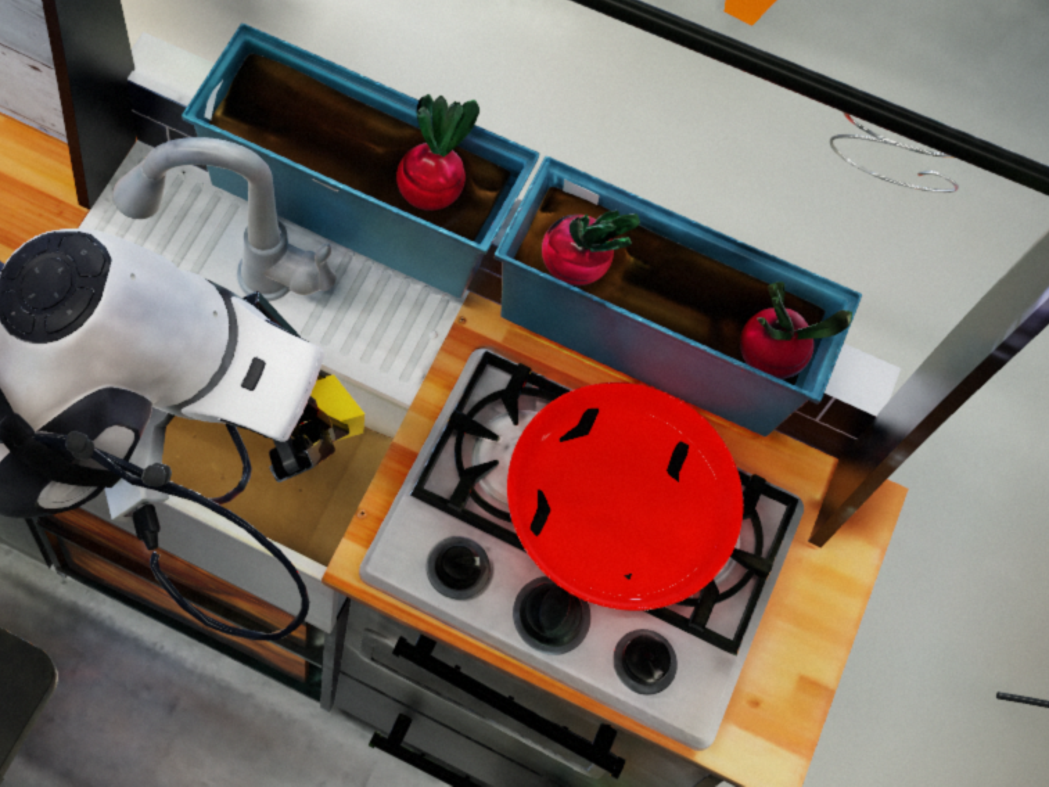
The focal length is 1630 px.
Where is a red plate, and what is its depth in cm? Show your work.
Location: (613, 518)
Edge pixels: (507, 496), (742, 496)
Span in pixels = 742 - 507 = 235 px
True span: about 18.3 cm
Depth = focal length * true span / span in pixels = 1630 * 18.3 / 235 = 126.9 cm
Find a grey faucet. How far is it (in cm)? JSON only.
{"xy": [135, 197], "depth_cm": 123.9}
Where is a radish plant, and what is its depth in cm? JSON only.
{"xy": [431, 161], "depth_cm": 125.2}
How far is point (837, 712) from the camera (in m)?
1.81
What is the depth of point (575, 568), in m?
1.25
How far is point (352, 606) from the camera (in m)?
1.38
